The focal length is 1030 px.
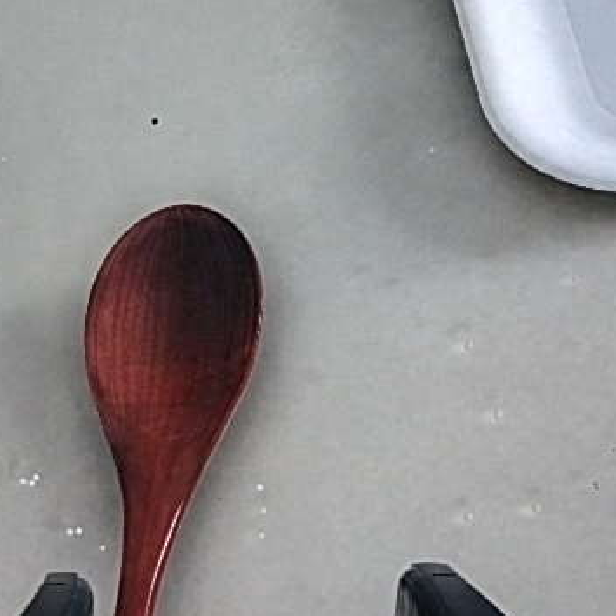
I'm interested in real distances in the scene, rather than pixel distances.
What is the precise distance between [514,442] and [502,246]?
0.044 m

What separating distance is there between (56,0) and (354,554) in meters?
0.188

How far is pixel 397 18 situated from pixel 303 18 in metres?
0.024

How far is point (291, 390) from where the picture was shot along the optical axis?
0.730ft

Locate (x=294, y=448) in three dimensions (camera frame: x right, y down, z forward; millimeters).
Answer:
(-3, 29, 216)

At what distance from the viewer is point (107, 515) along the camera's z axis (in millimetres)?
221

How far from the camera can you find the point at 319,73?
0.853ft

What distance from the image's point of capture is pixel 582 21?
0.240 meters

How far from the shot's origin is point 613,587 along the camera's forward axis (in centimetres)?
18.6

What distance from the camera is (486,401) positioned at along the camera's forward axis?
209mm

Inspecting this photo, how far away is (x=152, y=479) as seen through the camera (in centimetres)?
20.9

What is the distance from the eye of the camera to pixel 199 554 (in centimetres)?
21.1

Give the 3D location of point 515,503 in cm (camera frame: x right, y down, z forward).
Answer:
(3.9, 3.7, 19.8)

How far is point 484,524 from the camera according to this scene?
198 millimetres

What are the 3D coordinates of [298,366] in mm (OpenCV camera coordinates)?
(-2, 13, 225)
